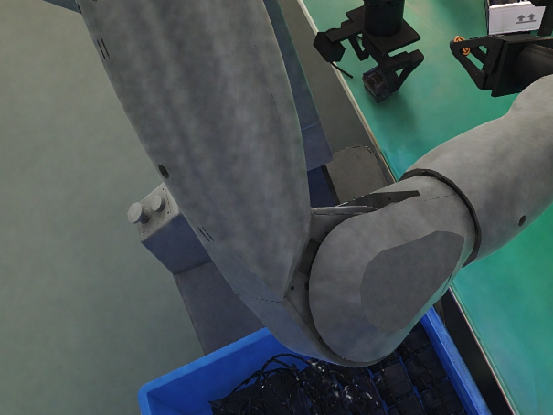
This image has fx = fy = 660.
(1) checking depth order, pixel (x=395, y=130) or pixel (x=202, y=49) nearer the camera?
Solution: pixel (x=202, y=49)
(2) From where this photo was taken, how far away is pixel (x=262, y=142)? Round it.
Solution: 0.41 m
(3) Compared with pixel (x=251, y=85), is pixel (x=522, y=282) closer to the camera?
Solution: no
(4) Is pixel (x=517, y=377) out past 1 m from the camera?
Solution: no
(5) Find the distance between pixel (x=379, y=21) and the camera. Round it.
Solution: 0.93 m
